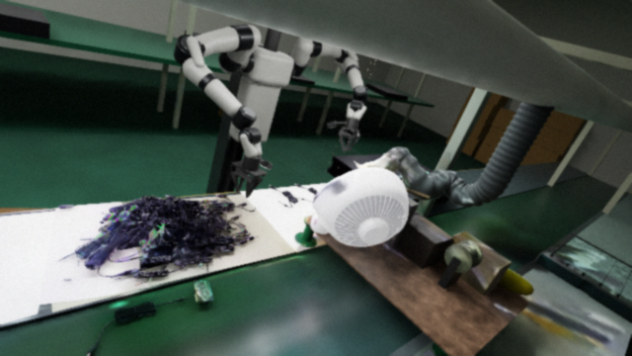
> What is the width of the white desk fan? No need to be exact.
27 centimeters.
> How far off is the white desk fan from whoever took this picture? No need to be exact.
93 centimeters.
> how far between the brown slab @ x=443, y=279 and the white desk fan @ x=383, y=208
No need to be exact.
30 centimeters.
